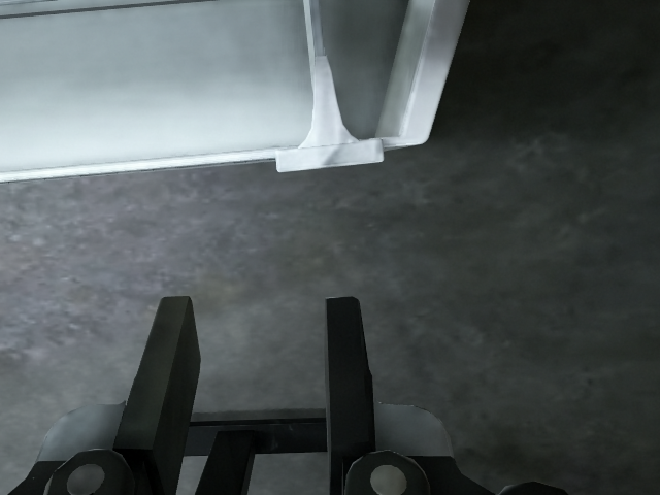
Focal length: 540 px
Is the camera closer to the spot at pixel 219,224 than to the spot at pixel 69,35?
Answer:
No.
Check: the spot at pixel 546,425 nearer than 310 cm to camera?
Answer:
Yes.
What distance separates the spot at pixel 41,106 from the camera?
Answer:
25.5 cm.
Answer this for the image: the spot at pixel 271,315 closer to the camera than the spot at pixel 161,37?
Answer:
No.
